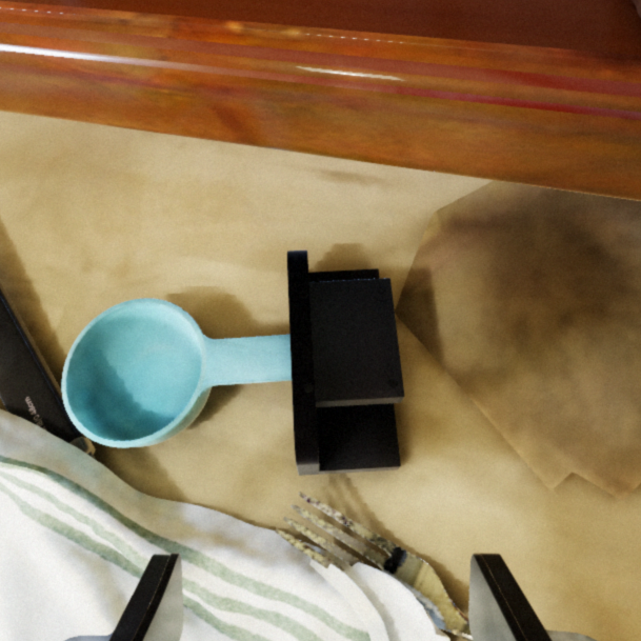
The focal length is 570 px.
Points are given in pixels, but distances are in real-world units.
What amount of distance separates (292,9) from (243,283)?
169 millimetres

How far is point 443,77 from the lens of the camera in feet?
0.493

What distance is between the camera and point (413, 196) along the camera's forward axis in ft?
1.046

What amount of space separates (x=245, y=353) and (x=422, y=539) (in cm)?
11.4

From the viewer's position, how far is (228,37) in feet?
0.539

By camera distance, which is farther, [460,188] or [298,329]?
[460,188]

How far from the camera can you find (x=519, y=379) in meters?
0.269

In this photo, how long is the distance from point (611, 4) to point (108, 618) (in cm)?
27.0

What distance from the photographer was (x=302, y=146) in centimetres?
18.6

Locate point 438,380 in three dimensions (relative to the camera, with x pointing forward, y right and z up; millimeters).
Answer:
(277, 57, -29)

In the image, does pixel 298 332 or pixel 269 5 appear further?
pixel 298 332

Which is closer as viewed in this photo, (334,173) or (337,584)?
(337,584)

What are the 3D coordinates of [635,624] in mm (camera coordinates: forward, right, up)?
(229, 125, -121)

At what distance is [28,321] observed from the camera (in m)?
0.321

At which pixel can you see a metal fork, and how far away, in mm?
(408, 565), 245 mm

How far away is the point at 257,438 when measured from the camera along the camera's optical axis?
0.913 ft

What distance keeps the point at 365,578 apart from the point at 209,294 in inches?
6.43

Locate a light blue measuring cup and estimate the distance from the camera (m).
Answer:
(124, 388), 0.293 m

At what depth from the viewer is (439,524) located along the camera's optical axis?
25.3 cm
